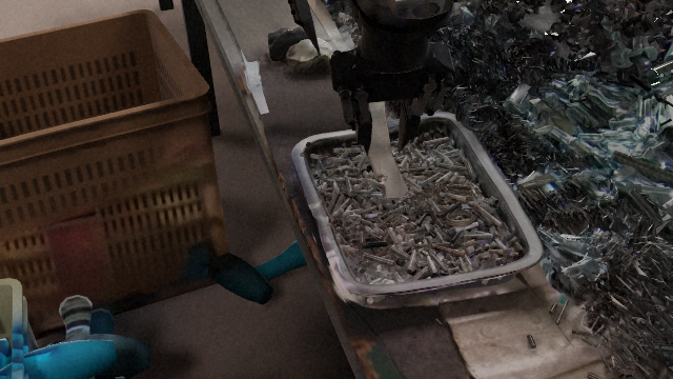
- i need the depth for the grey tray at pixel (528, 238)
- around 800mm
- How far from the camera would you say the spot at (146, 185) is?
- around 1548mm
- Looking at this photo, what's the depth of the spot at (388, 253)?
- around 802mm
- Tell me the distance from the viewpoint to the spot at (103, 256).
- around 1587mm
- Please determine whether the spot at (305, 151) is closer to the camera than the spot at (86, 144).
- yes
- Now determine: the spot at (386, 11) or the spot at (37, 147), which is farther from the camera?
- the spot at (37, 147)
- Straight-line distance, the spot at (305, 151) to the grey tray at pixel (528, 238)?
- around 253mm
